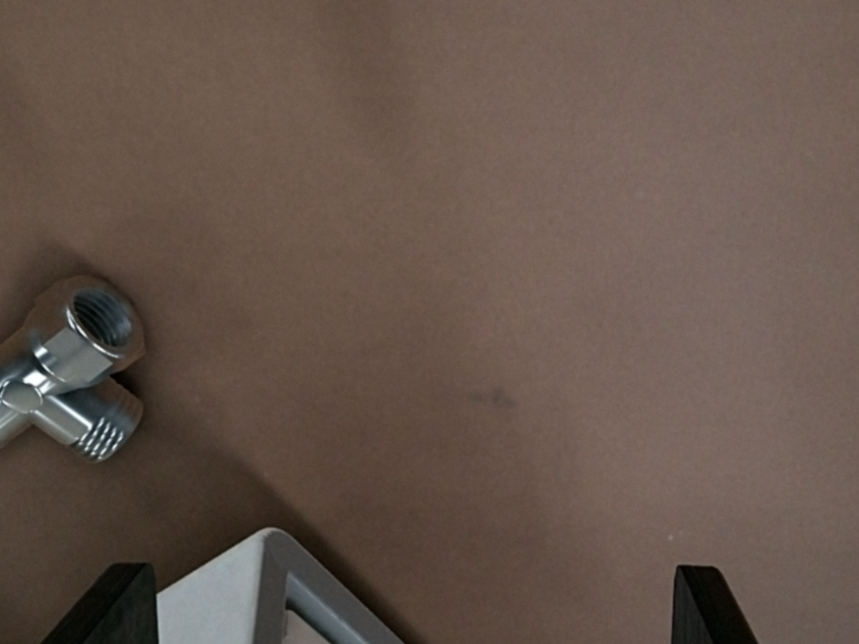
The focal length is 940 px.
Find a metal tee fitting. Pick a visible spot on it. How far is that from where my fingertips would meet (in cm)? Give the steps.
Where the fingertips would meet: pixel (419, 587), depth ~ 16.2 cm
Metal tee fitting: pixel (68, 317), depth ~ 22.4 cm
Forward = object depth - fingertip depth = 22.4 - 16.2 = 6.2 cm
Right of the fingertips ~ -8.7 cm
Down from the fingertips ~ -4.4 cm
Straight-line distance = sqrt(forward**2 + right**2 + down**2) = sqrt(6.2**2 + (-8.7)**2 + (-4.4)**2) = 11.6 cm
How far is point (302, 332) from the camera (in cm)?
25.8
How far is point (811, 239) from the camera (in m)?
0.257
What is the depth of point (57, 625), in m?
0.128
